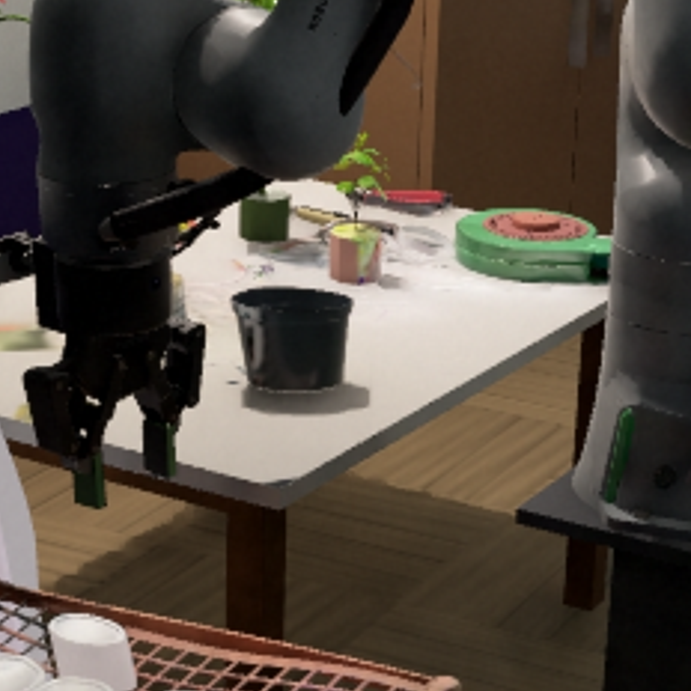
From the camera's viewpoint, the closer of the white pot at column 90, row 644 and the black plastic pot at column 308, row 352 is the white pot.
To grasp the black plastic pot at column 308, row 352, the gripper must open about 0.09 m.
